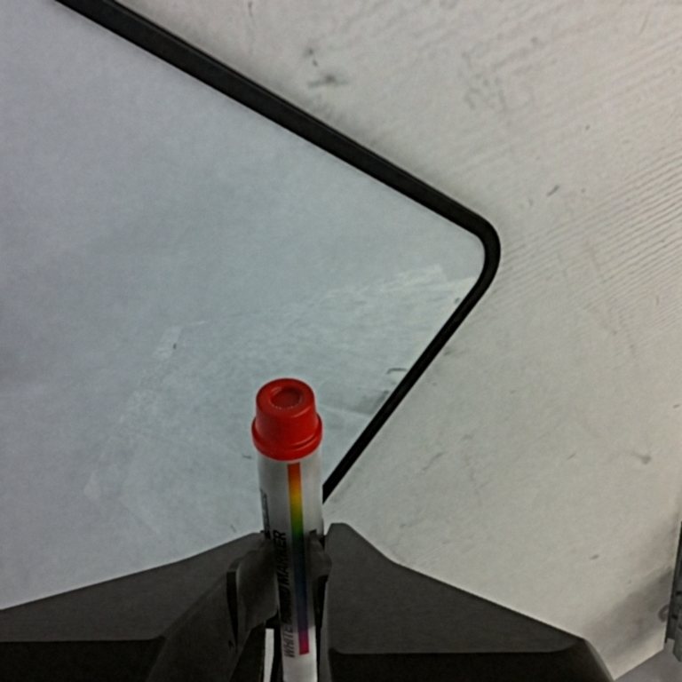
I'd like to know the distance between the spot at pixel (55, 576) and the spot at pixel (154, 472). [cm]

5.4 centimetres.

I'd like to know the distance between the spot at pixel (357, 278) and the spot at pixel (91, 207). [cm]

8.5 centimetres.

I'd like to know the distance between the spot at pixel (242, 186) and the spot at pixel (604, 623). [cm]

47.5 centimetres.

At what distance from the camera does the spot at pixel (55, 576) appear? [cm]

25.5 centimetres.

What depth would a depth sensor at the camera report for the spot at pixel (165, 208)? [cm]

19.1 centimetres.

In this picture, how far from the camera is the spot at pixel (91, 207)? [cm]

18.2 centimetres.

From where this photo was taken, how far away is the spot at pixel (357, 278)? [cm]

23.3 centimetres.

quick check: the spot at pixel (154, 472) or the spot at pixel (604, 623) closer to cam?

The spot at pixel (154, 472).

